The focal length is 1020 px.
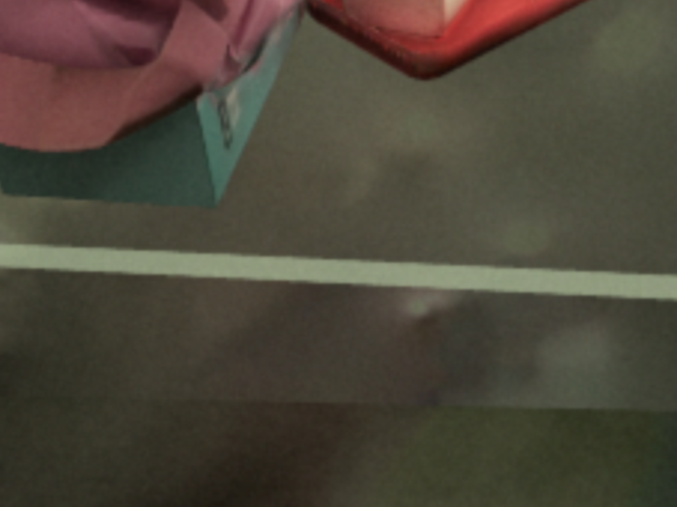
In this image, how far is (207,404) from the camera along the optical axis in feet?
4.107

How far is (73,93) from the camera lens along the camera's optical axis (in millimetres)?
292

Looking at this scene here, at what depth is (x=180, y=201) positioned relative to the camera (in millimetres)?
338

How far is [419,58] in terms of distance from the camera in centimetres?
37.3

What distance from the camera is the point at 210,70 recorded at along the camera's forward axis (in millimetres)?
307

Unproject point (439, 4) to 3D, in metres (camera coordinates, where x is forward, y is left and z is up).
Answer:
(0.381, -0.039, 0.095)

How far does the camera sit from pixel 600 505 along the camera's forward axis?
3.564ft

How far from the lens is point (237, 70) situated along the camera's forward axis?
0.319 metres

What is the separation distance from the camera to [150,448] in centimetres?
121.4

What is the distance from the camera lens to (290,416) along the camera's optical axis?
122.4cm
